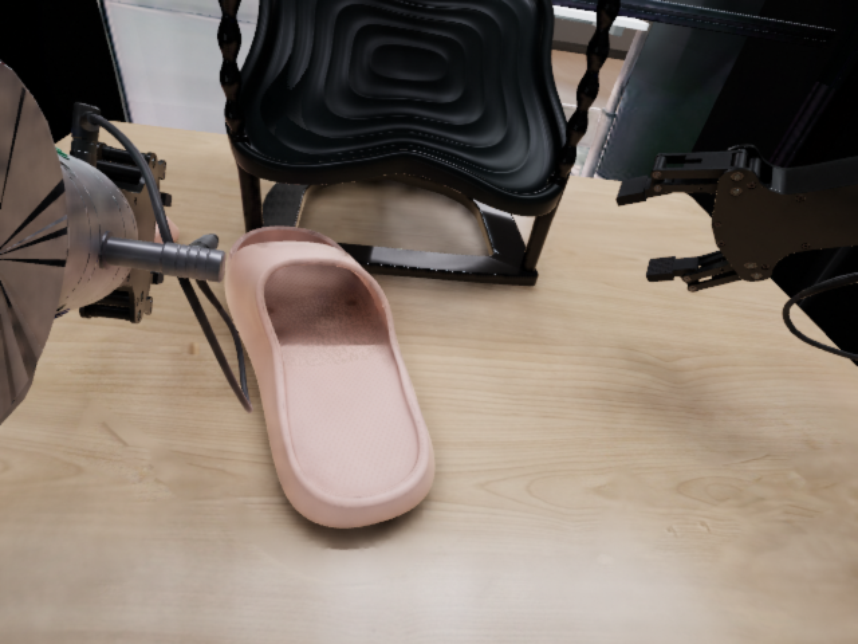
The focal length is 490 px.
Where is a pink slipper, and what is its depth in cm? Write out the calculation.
Location: (343, 413)
Edges: (260, 392), (400, 351)
Span in pixels = sqrt((400 - 260)^2 + (392 - 351)^2) = 146 px
Physical span ≈ 9.1 cm
Distance from the camera = focal length * physical span / span in pixels = 490 * 9.1 / 146 = 30.5 cm
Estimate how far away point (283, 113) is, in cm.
39.8
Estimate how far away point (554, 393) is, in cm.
35.5
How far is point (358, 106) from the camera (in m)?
0.413
